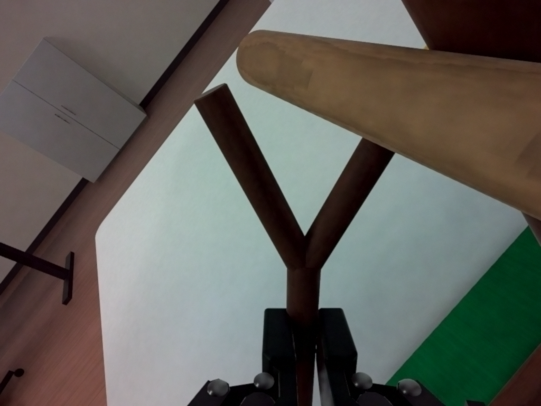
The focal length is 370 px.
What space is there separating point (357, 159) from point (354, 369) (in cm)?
5.0

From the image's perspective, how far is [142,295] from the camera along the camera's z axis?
38.0cm

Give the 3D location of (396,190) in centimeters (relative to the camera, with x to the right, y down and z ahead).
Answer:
(7.8, -0.8, 22.8)

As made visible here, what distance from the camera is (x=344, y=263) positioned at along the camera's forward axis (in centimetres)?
22.7

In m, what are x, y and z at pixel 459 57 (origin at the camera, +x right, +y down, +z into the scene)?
(0.021, -0.016, 0.042)

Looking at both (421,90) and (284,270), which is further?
(284,270)

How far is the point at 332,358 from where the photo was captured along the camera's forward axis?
0.086 meters

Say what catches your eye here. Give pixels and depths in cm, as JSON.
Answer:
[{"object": "forked stick", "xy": [258, 177], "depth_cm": 8.2}, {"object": "ridge pole", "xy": [490, 121], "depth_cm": 3.5}]

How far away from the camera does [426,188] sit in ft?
0.702

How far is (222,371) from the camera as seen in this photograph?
0.817 feet

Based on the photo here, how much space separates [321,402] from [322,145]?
0.233 m

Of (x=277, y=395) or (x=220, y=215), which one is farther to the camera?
(x=220, y=215)

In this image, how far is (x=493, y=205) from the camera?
0.598ft

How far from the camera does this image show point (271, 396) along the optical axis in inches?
3.24

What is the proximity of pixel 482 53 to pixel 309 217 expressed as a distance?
0.732 feet

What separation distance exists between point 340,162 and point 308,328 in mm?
192

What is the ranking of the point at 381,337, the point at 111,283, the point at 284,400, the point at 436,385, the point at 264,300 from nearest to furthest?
the point at 284,400 → the point at 436,385 → the point at 381,337 → the point at 264,300 → the point at 111,283

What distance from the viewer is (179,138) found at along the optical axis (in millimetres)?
549
